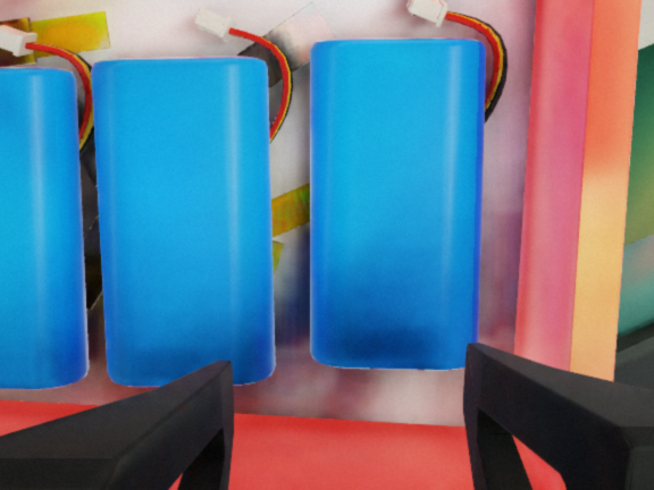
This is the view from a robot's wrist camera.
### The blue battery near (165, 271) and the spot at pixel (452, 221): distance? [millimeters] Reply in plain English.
Looks like 59 millimetres.

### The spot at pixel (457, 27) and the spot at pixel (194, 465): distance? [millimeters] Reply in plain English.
Looks like 106 millimetres.

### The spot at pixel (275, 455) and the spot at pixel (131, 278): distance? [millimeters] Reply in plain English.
Looks like 49 millimetres.

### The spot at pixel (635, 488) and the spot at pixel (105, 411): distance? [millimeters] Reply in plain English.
Looks like 64 millimetres.

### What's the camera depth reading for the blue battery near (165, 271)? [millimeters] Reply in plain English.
Close to 176 millimetres.

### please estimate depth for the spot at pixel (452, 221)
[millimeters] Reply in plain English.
Around 173 millimetres.

